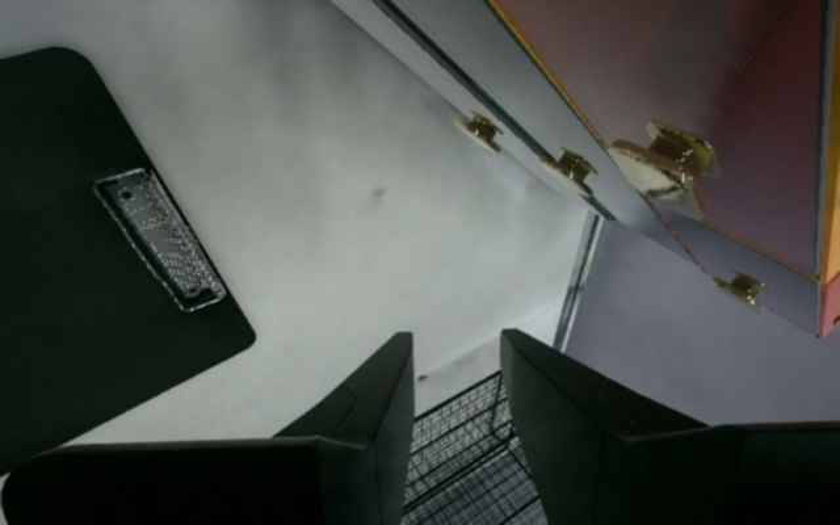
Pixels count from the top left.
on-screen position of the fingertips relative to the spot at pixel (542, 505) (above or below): Above
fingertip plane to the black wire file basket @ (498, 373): 32.9cm
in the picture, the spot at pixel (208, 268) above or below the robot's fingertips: Above
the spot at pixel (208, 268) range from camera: 27.3cm
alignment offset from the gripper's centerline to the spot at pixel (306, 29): Left by 6.9cm, up by 10.2cm
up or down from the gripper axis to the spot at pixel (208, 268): Down
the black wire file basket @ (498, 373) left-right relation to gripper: Right
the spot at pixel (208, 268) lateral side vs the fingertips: Left
